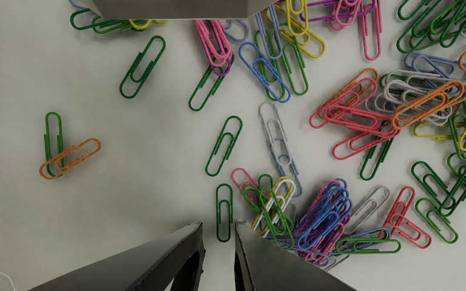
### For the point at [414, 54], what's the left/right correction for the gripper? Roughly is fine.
3 inches to the right.

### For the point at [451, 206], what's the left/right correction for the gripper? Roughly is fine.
5 inches to the right.

